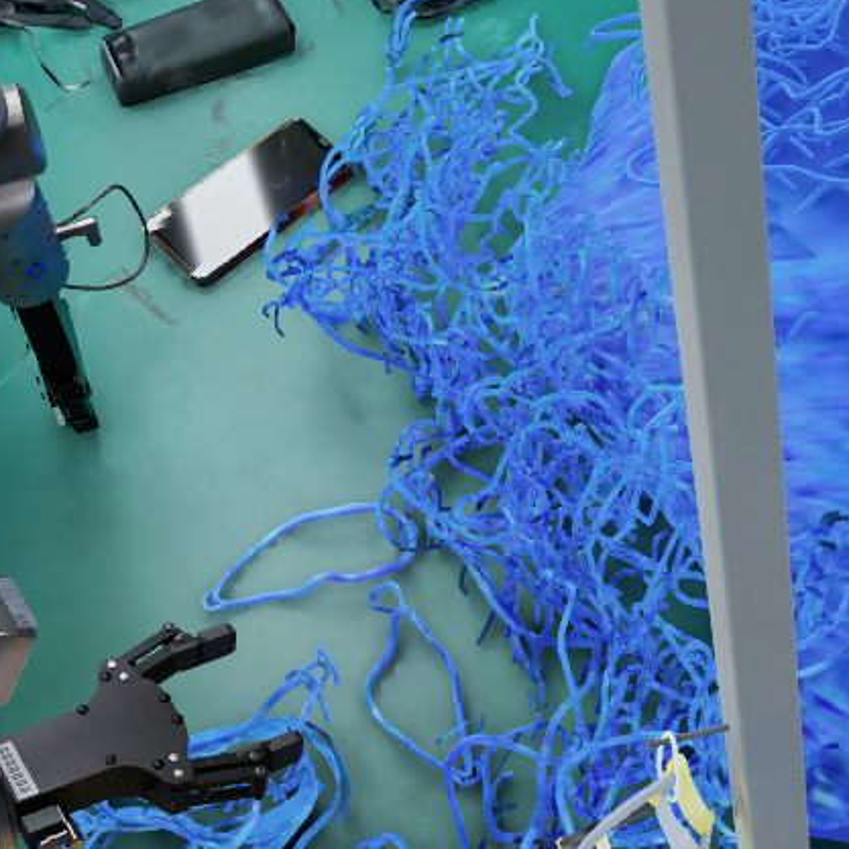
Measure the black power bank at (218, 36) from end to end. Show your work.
True size: about 15.3 cm
Edge pixels: (106, 74), (286, 14)
Apparent size = sqrt((286 - 106)^2 + (74 - 14)^2) = 190 px
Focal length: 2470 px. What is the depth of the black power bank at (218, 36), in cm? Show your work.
Depth = focal length * true size / apparent size = 2470 * 15.3 / 190 = 198.9 cm
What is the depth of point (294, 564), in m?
1.685
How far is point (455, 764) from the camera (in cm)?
157.4
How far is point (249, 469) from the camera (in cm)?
174.1
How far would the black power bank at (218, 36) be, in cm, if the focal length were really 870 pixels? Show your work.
Depth = focal length * true size / apparent size = 870 * 15.3 / 190 = 70.1 cm
